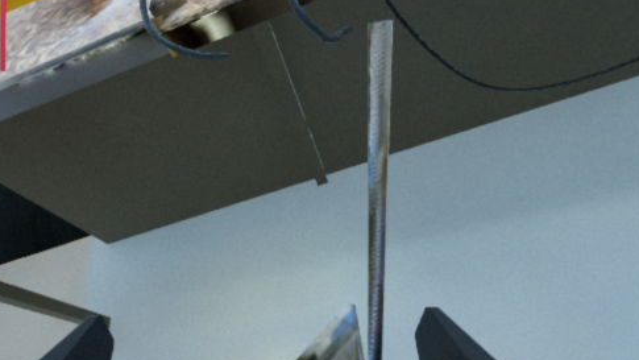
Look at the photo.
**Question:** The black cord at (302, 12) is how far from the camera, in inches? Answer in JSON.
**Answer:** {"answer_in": 11.9}

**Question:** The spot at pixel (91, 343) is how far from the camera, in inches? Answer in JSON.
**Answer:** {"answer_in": 3.3}

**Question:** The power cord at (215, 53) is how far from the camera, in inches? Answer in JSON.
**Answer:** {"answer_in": 13.5}

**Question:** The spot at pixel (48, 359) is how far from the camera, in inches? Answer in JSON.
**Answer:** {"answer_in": 2.8}

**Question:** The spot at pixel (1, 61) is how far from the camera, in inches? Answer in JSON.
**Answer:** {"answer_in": 13.6}

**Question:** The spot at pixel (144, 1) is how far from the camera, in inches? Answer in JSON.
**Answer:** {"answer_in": 12.8}

